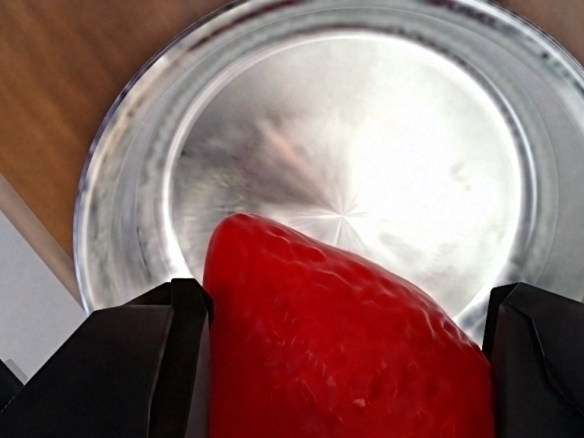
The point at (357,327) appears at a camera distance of 6.4 cm.
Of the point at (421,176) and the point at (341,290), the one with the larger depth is the point at (421,176).
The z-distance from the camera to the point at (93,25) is 11.4 cm.
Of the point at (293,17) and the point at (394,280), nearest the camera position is the point at (394,280).
